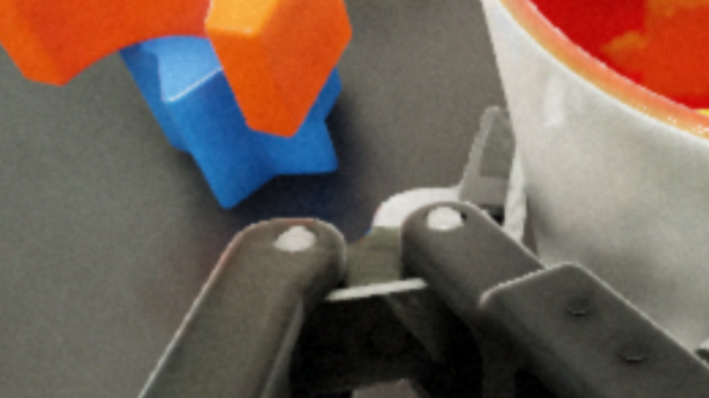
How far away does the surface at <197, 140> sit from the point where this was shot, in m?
I'd estimate 0.204 m.
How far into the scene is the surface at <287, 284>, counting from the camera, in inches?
Its depth is about 4.4 in.
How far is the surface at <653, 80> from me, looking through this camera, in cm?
Around 18.0 cm.
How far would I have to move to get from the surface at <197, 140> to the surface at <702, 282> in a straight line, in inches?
It comes to 4.9 in.
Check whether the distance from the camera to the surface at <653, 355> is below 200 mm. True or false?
True.
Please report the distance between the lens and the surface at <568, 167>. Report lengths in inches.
The depth is 4.3 in.
